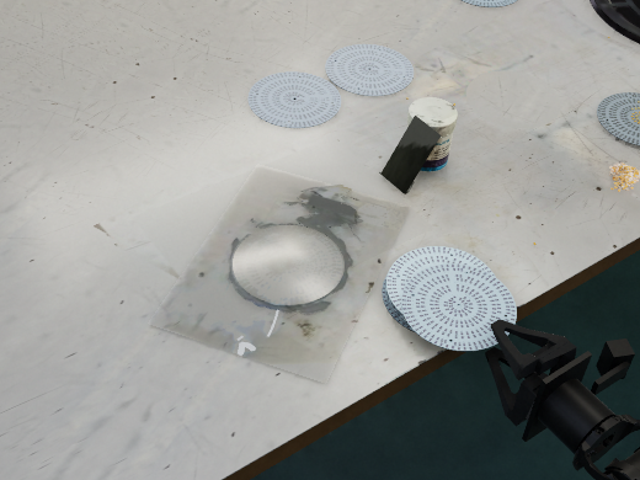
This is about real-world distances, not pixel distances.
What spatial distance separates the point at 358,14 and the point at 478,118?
11.82 inches

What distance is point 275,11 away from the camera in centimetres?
145.2

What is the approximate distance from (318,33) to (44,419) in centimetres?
75.2

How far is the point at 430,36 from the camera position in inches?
55.98

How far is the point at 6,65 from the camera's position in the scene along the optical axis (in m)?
1.321

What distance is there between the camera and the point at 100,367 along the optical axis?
950 mm

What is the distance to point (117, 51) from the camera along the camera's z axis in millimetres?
1358

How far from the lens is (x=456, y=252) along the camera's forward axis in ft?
3.498

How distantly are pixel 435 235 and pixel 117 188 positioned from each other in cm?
39.2

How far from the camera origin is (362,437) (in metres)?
1.837

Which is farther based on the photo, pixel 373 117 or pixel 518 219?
pixel 373 117

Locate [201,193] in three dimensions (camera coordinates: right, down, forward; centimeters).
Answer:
(-14.5, -5.6, 114.6)

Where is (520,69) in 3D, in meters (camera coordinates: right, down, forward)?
(0.297, -0.251, 1.369)

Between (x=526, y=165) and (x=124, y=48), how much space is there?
59.8 cm

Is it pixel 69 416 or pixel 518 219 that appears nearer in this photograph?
pixel 69 416

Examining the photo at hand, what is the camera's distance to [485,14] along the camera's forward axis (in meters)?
1.475
